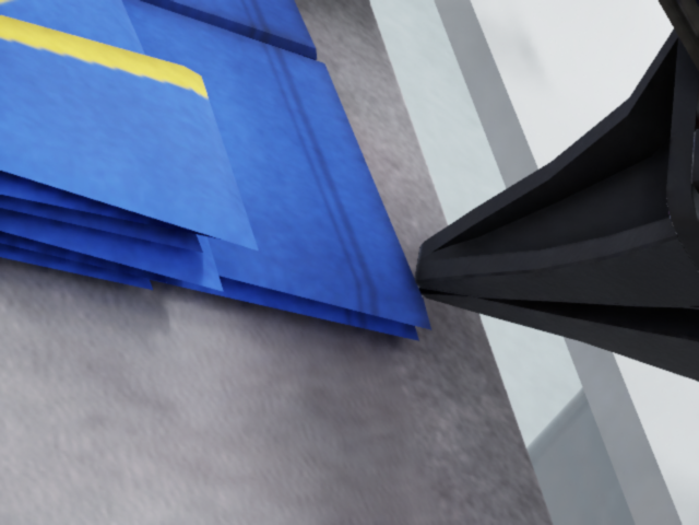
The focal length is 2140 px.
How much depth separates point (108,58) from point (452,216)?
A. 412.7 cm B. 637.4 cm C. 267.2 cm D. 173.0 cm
D

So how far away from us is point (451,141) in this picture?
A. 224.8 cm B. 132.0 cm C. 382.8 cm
A

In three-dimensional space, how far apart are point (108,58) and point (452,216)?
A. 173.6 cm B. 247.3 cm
A

